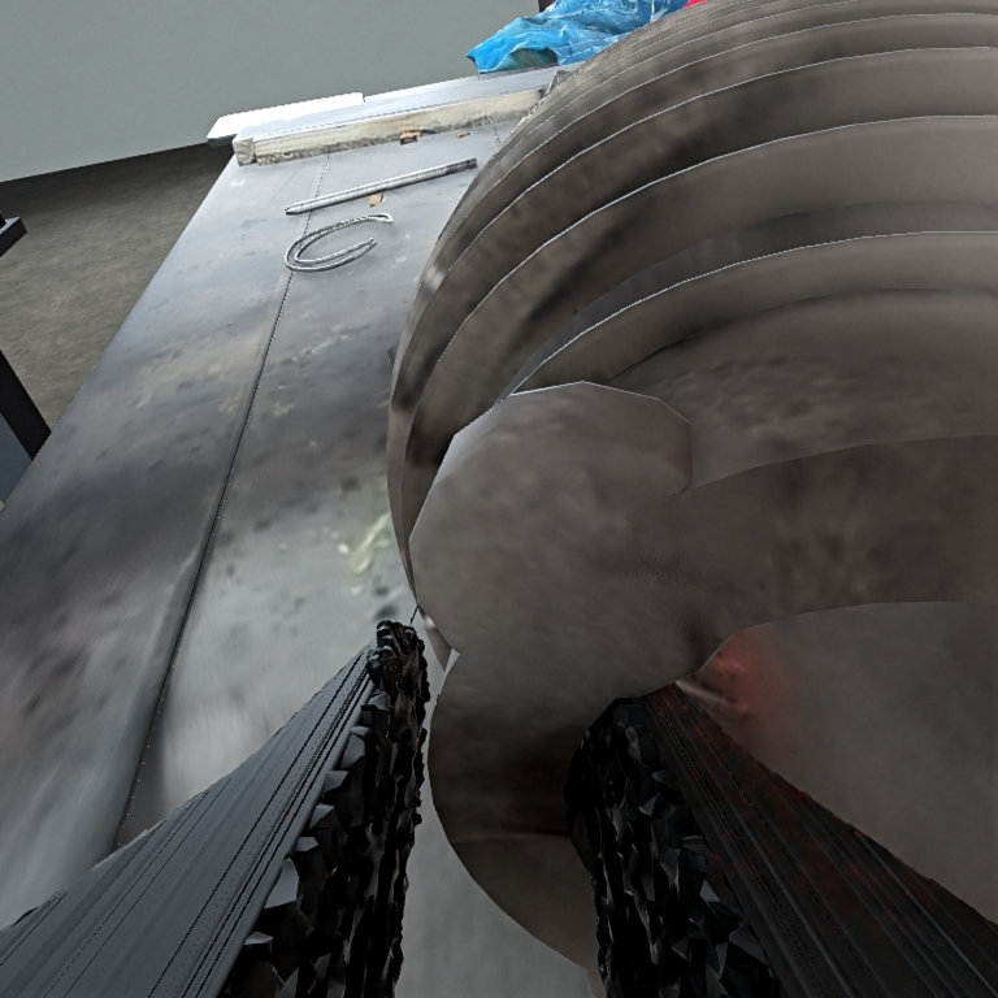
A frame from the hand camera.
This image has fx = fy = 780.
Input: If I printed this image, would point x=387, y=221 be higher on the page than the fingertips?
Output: yes
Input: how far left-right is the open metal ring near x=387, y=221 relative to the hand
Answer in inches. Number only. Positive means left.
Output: 2.4
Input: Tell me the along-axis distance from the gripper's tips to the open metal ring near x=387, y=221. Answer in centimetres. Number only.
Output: 38.1
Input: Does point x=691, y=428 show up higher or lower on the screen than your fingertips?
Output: higher
